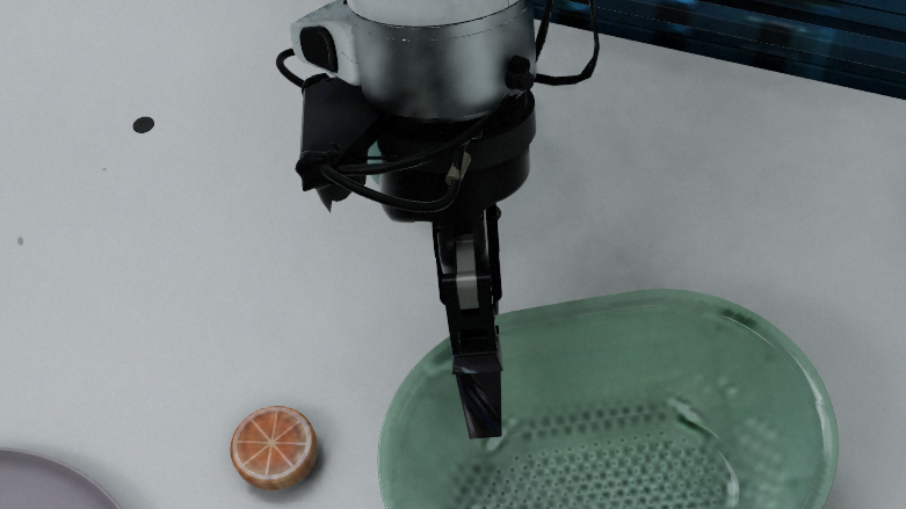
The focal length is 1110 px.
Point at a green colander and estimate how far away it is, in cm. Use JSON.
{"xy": [602, 430], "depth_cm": 73.6}
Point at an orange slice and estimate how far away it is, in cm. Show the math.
Position in the image: (282, 431)
Edges: (235, 467), (313, 429)
Span in pixels = √((313 − 235)² + (467 − 429)²) = 87 px
True span ≈ 5.5 cm
Depth = focal length × true span / span in pixels = 1110 × 5.5 / 87 = 70.2 cm
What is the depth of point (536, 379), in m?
0.71
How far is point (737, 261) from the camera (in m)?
0.80
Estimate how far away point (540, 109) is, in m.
0.88
